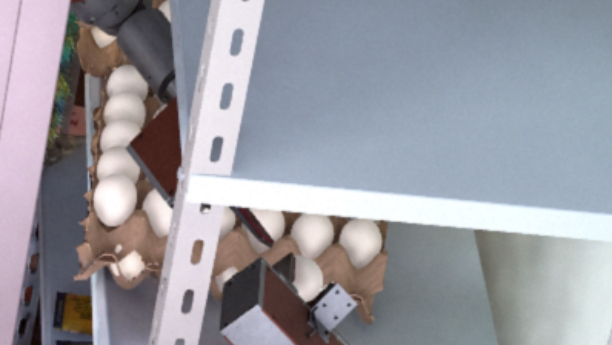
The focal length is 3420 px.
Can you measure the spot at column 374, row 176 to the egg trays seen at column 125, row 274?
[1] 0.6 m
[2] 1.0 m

[1]

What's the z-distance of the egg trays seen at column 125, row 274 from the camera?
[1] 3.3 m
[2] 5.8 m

[1]

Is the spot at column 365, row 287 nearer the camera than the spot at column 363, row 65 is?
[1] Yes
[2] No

[2]

